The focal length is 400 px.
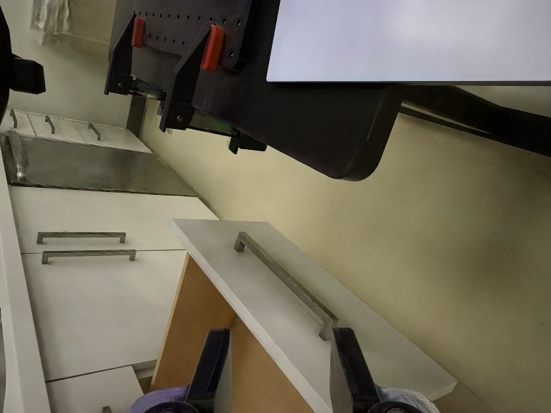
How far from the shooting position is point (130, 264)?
3.760 ft

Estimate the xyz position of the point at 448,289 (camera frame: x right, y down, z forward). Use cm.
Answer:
(41.7, 19.9, 96.5)

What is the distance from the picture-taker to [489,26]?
17.4 centimetres

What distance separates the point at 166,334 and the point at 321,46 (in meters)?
0.662

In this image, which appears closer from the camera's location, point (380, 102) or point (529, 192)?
point (380, 102)

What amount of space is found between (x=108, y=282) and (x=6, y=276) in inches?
8.86

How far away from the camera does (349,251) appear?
3.971 feet

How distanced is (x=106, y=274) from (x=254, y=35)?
915 mm

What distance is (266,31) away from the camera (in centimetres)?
31.6

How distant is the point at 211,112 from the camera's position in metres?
0.381

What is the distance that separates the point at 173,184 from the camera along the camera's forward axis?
1870mm

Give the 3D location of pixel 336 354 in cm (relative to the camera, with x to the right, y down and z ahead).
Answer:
(1.6, 4.0, 10.7)

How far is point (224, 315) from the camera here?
83.3 centimetres

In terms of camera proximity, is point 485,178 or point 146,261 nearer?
point 485,178

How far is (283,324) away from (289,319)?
1.7cm

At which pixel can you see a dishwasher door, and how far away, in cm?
(135,168), 190.4 cm

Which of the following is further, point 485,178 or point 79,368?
point 485,178

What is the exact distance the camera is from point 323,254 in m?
1.290
